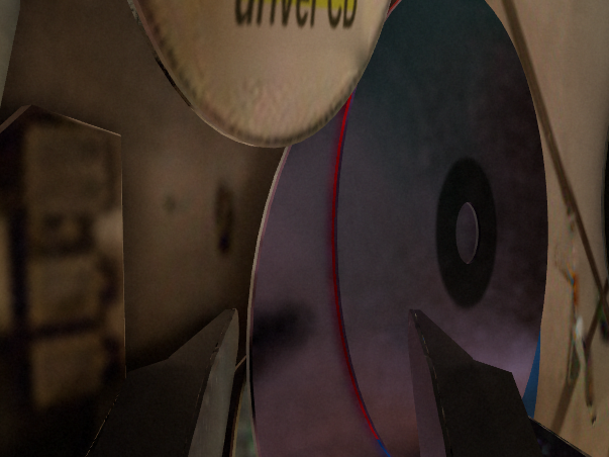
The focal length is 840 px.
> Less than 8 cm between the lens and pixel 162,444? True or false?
false
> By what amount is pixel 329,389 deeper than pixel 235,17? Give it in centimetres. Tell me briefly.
by 6.0 cm
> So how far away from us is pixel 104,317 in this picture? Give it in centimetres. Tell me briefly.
Roughly 12.9 cm.
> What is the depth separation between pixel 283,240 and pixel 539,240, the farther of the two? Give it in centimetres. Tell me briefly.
Pixel 539,240 sits 10.4 cm further back.
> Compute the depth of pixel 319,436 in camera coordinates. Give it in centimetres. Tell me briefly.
I'd estimate 15.3 cm.
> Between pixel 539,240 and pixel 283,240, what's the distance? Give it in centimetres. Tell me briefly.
Roughly 12.7 cm in a straight line.
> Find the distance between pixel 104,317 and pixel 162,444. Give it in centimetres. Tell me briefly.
About 3.0 cm, straight-line.
